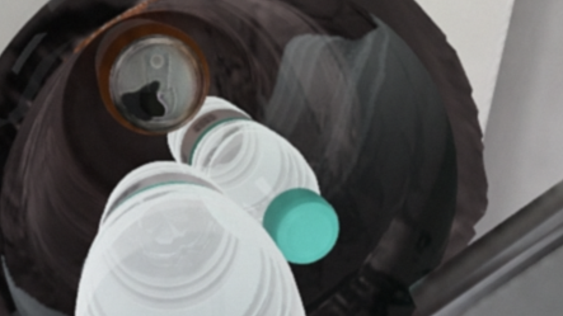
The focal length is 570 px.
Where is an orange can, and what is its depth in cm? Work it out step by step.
Location: (131, 72)
Opposite edges: (152, 20), (152, 134)
Apparent size = 134 - 20 = 114 px
Real size: about 6.6 cm
Depth = focal length * real size / apparent size = 570 * 6.6 / 114 = 33.0 cm
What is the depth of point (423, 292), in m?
0.09
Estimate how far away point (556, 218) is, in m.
0.08
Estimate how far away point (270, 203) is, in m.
0.26
